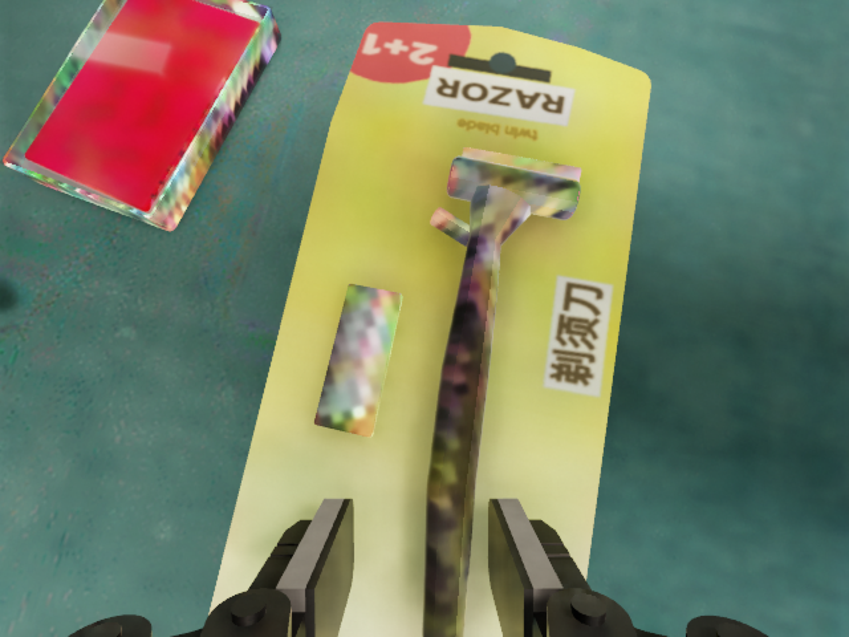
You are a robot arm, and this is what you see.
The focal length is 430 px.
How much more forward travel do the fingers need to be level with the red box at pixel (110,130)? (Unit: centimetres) 11 cm
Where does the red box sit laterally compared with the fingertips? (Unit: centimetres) 15 cm left
